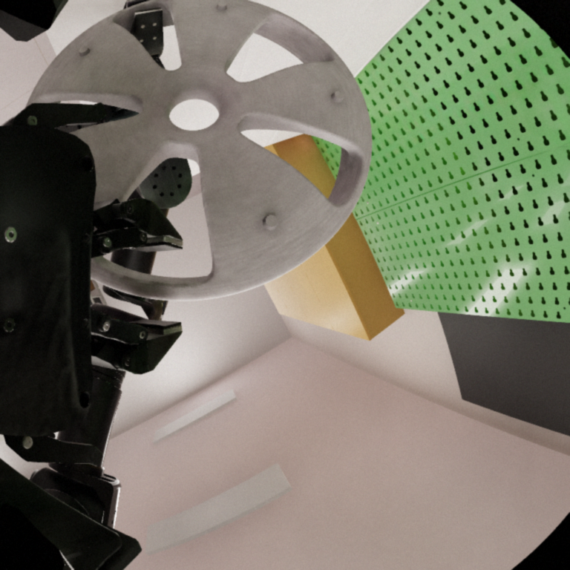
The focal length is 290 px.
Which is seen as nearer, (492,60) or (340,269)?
(492,60)

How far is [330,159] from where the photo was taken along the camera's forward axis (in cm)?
128.7

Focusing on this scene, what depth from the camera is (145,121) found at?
6.66 inches

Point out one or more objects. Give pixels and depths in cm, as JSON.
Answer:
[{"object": "gray spoked wheel", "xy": [266, 209], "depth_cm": 18.4}]

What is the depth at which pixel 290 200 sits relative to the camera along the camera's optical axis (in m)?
0.188

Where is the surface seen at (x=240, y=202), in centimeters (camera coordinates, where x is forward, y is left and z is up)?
(18.0, 2.8, 5.2)

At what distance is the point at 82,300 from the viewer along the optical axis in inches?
2.46

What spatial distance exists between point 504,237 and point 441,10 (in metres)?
0.684

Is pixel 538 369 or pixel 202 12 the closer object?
pixel 202 12

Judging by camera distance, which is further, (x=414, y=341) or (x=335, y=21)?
(x=414, y=341)

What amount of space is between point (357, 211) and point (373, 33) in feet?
2.746

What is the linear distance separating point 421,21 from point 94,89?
87.2cm

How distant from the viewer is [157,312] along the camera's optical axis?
433 mm

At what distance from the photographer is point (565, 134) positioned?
1.250 feet

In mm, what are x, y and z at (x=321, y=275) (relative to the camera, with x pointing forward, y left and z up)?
(1710, -217, 55)

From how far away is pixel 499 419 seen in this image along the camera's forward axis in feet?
3.907

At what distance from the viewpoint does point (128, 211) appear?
0.101m

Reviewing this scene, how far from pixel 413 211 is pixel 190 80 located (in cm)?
100.5
